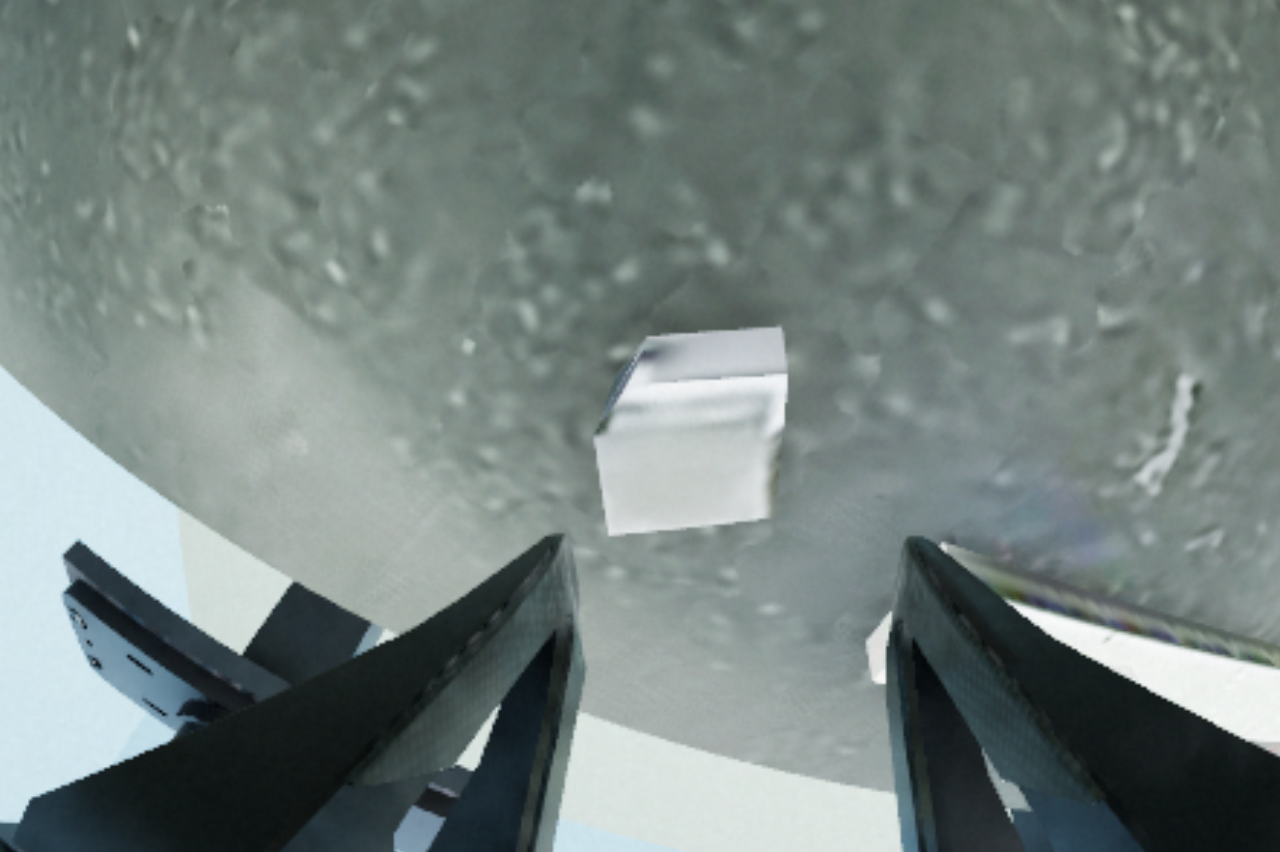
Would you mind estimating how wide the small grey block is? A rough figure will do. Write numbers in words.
Three centimetres.
